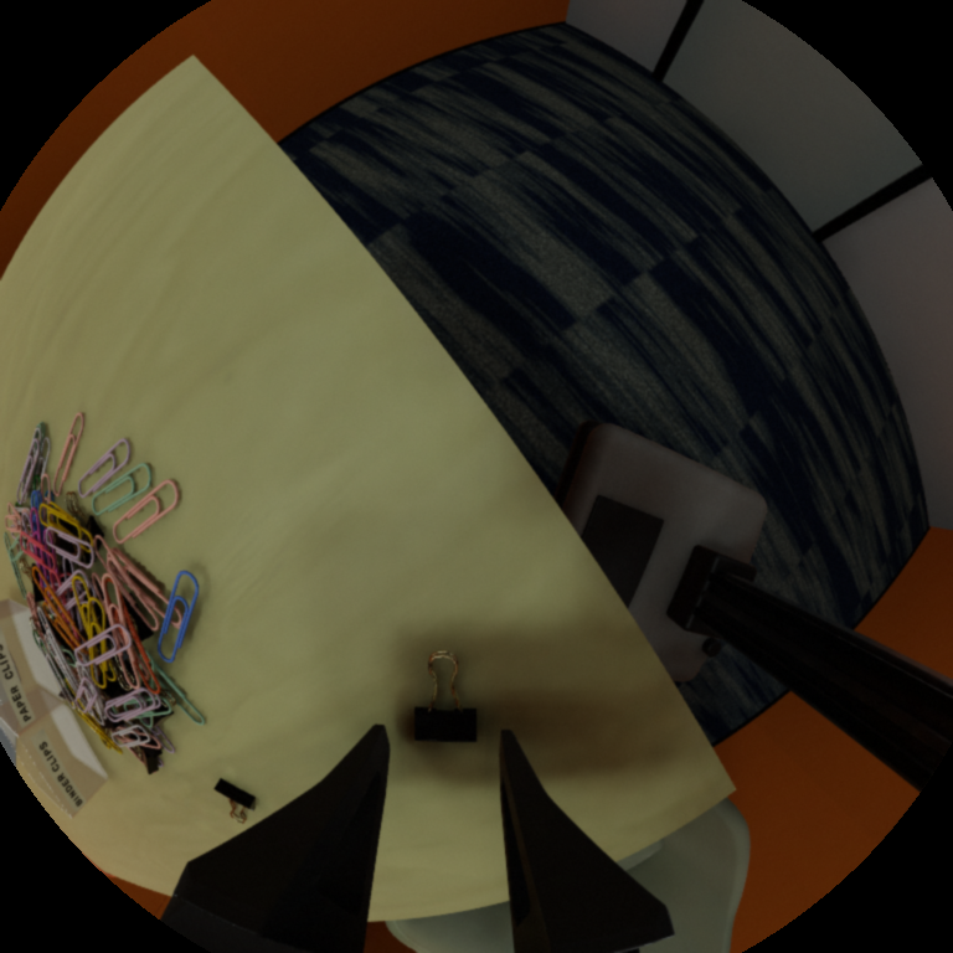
The loose paper clip near (150,519) lies ahead of the gripper tips, along the gripper axis, by 2.0 centimeters.
The lateral and vertical move bringing the gripper in line with the binder clip near (457,720) is 0.4 centimeters to the right and 0.2 centimeters up.
Compared with the jaws, the spot at (395,390) is off to the left.
To line the gripper up with the loose paper clip near (150,519), it needs to move 11.0 centimeters to the left.
